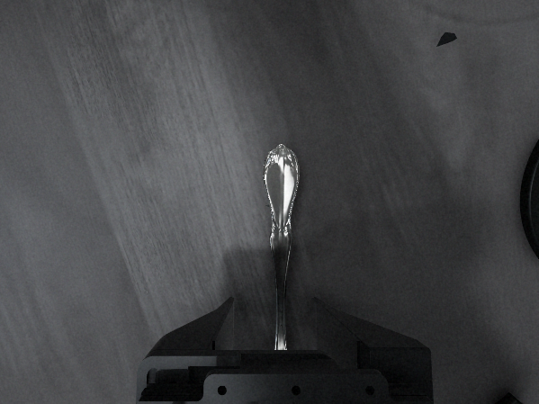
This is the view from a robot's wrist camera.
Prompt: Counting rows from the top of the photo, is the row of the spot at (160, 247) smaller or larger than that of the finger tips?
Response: Smaller

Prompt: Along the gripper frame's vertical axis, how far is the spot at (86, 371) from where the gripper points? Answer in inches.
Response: Down 1.6 inches

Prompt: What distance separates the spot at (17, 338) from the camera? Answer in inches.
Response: 7.8 inches

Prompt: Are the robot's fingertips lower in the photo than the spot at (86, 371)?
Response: No

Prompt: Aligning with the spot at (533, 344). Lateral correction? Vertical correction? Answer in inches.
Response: Right 5.8 inches and down 0.8 inches

